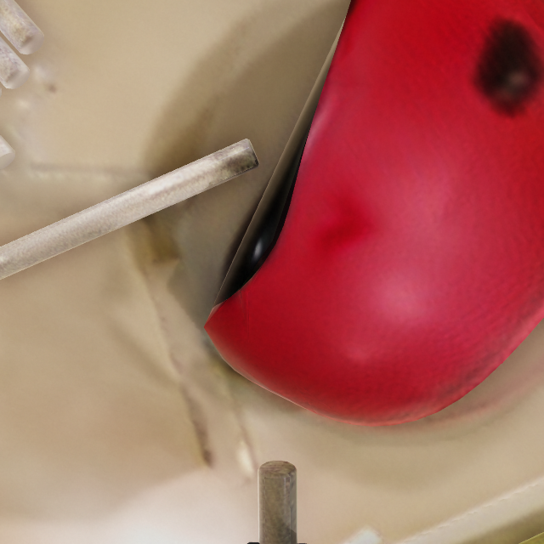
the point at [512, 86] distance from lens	0.09m
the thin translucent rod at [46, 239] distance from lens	0.12m
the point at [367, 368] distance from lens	0.11m
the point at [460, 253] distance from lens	0.10m
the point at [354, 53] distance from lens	0.09m
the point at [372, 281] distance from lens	0.10m
